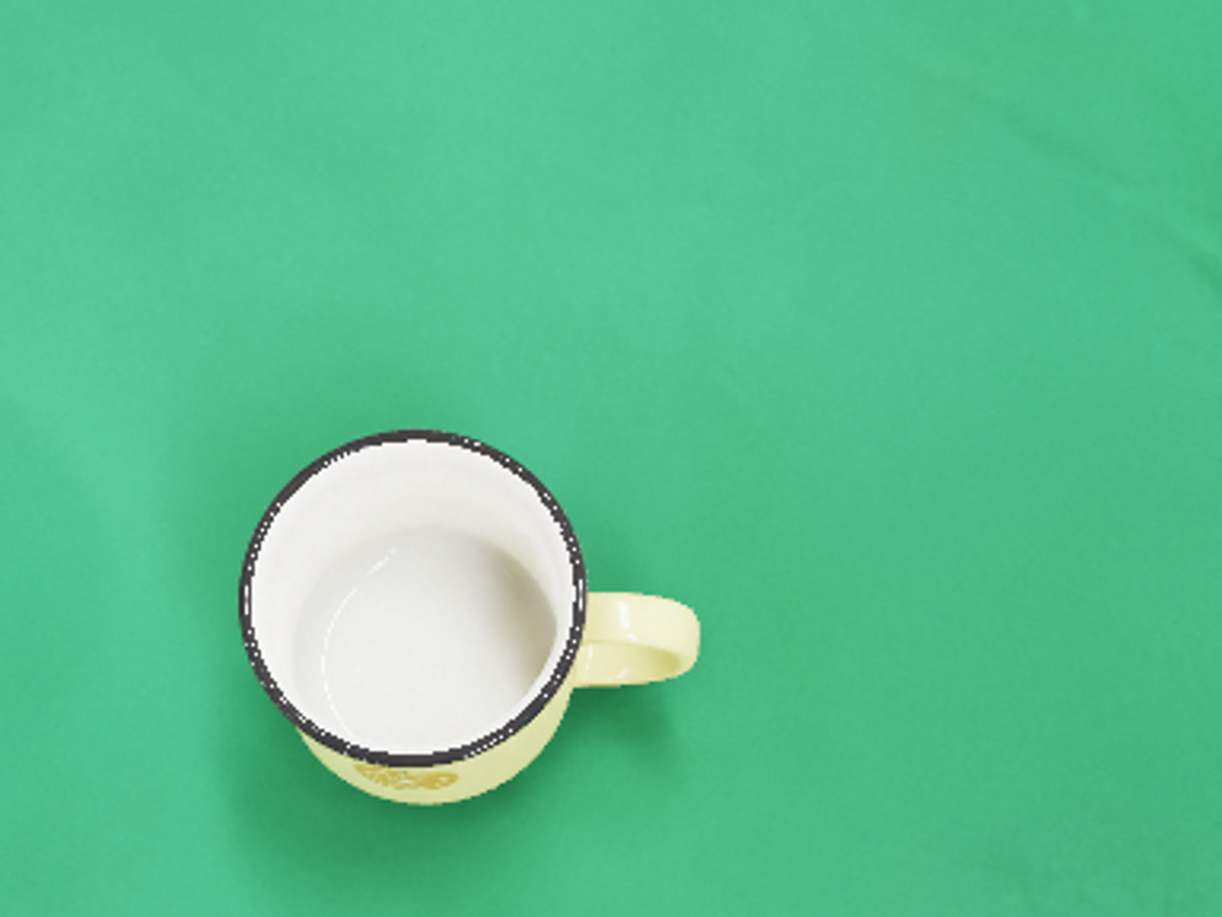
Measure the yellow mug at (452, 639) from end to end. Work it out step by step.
True size ≈ 10.5 cm
Edges: (280, 490), (555, 728)
Apparent size = √((555 − 280)² + (728 − 490)²) = 364 px
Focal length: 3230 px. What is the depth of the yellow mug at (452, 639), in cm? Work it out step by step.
Depth = focal length × true size / apparent size = 3230 × 10.5 / 364 = 93.2 cm
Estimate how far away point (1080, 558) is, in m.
0.964
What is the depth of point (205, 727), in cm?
96.4
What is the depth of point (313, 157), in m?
1.007
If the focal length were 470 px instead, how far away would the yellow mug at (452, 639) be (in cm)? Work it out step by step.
Depth = focal length × true size / apparent size = 470 × 10.5 / 364 = 13.6 cm
